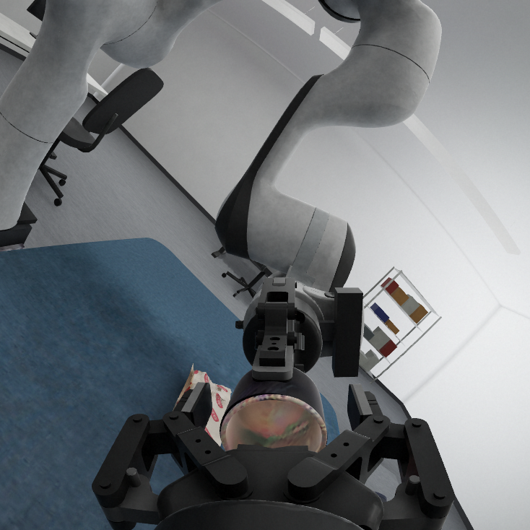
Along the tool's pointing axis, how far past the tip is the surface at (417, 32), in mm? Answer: 148mm.
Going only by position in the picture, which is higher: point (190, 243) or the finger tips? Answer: Point (190, 243).
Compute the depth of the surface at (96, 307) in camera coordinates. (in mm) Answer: 414mm.
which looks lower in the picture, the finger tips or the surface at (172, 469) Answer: The surface at (172, 469).
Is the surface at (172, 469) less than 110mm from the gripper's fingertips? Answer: No.
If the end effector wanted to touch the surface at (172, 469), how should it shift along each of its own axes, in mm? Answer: Left: 129mm, then down: 162mm, then forward: 84mm.
